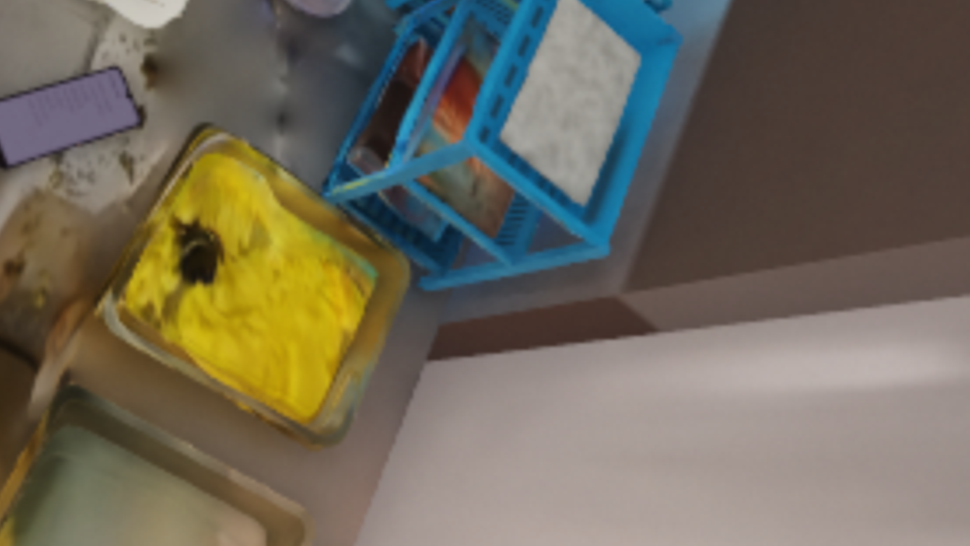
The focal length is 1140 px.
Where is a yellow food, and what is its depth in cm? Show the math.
Position in the image: (309, 302)
Opposite edges: (210, 362), (297, 218)
Size in pixels = √((297 - 210)² + (362 - 218)²) = 168 px
True size ≈ 19.4 cm
Depth = focal length × true size / size in pixels = 1140 × 19.4 / 168 = 131.6 cm
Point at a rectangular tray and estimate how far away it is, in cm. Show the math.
Position in the image: (390, 295)
Opposite edges: (147, 222), (381, 347)
Size in pixels = √((381 - 147)² + (347 - 222)²) = 265 px
True size ≈ 30.4 cm
Depth = focal length × true size / size in pixels = 1140 × 30.4 / 265 = 130.8 cm
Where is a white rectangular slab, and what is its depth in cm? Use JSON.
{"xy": [583, 92], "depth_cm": 120.5}
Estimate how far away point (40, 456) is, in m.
1.11
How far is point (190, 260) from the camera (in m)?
1.22
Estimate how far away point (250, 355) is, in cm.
123.4
